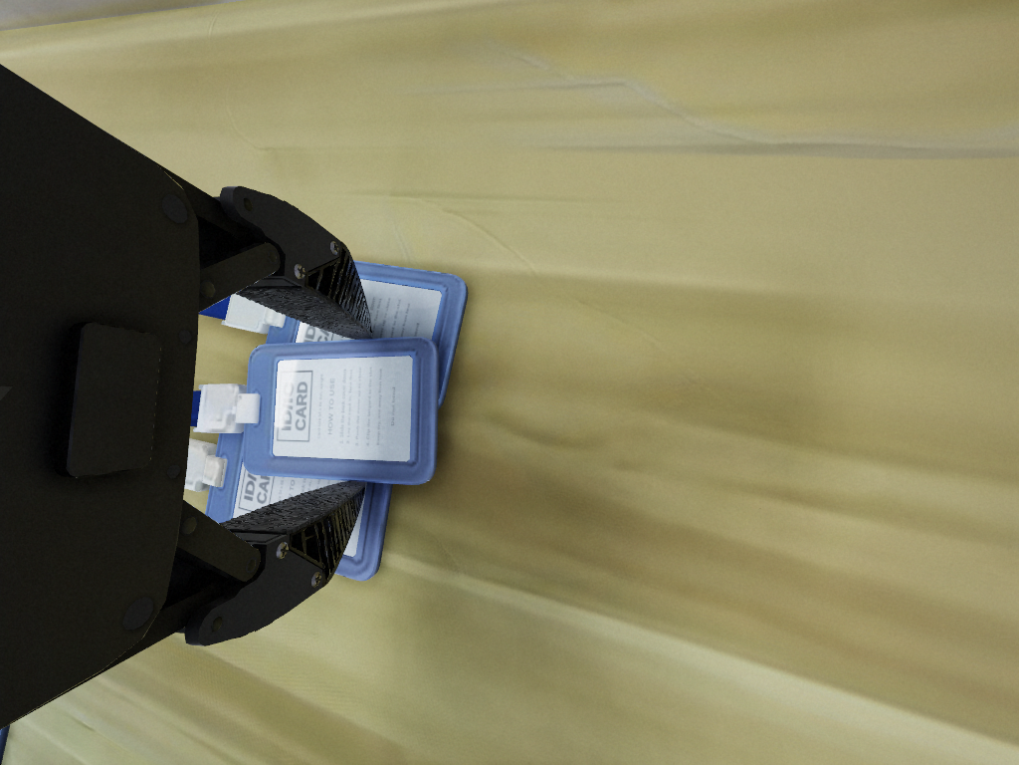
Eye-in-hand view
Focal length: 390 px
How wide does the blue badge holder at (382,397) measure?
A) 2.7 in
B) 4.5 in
A
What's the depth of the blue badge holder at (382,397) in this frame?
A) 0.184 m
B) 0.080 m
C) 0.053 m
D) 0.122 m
A
